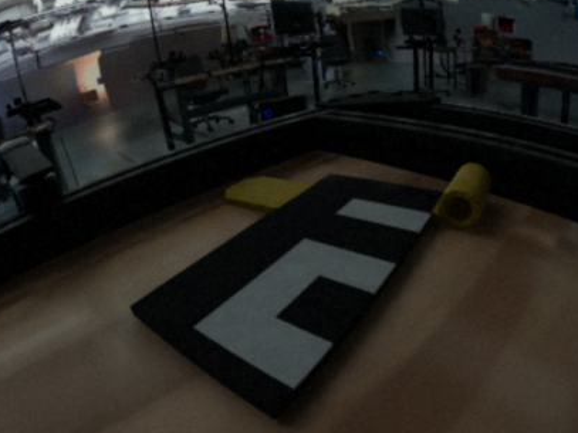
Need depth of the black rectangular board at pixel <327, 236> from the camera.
0.102 metres
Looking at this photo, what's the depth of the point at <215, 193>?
0.157 metres
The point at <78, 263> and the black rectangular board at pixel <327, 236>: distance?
0.094 metres
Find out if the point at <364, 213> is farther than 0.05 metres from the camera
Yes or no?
yes
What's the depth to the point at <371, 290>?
0.078 metres
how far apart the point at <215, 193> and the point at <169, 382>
0.103 metres
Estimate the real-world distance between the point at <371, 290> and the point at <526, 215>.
0.075 metres
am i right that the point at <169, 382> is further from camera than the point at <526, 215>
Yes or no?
no
